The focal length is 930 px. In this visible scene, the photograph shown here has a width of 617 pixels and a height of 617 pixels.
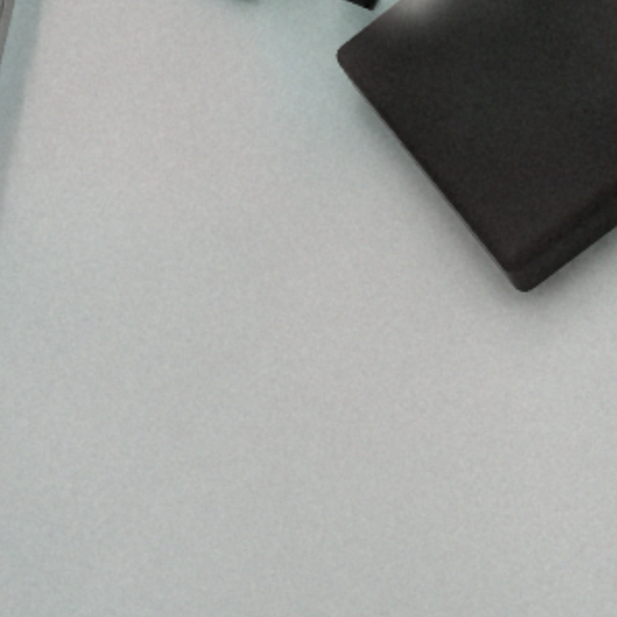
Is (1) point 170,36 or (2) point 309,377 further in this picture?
(1) point 170,36

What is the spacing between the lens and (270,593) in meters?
0.263

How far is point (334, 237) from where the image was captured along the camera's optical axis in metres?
0.293

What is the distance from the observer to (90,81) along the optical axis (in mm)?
363

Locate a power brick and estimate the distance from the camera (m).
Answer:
(545, 104), 0.255 m

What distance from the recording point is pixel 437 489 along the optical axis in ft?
0.832

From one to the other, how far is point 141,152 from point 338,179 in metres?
0.082

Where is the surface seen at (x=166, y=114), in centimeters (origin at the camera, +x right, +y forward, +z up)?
(-5.3, 34.1, 7.2)

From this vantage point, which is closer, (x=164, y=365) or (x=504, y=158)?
(x=504, y=158)

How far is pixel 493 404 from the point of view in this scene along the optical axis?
25.5cm

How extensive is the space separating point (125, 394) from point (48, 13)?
18.2 centimetres

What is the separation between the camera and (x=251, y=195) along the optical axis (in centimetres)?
31.2

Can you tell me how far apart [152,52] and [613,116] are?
7.33 inches

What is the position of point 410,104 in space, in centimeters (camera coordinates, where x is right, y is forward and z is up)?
(3.0, 27.2, 6.1)

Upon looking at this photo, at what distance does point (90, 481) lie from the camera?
0.299 meters

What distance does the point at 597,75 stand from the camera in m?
0.251

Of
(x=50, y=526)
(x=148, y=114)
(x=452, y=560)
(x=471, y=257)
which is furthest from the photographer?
(x=148, y=114)

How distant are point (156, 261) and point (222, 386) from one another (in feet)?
0.179
